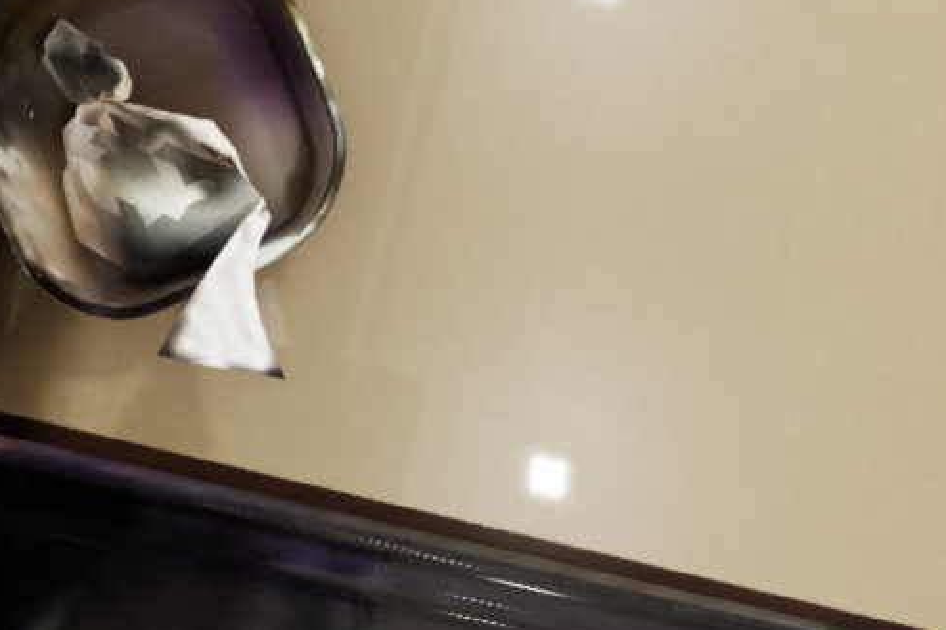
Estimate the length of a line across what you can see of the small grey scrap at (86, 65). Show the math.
Actual size ≈ 2.3 cm
Opposite edges: (63, 89), (105, 47)
Size in the image = √((105 − 63)² + (89 − 47)²) = 59 px
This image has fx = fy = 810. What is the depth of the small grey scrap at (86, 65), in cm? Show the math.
Distance = focal length × actual size / size in the image = 810 × 2.3 / 59 = 31.6 cm
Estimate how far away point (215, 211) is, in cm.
31.1
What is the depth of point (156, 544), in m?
0.362
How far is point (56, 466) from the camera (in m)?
0.358
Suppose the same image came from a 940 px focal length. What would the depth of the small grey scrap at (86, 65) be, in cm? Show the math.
Distance = focal length × actual size / size in the image = 940 × 2.3 / 59 = 36.6 cm
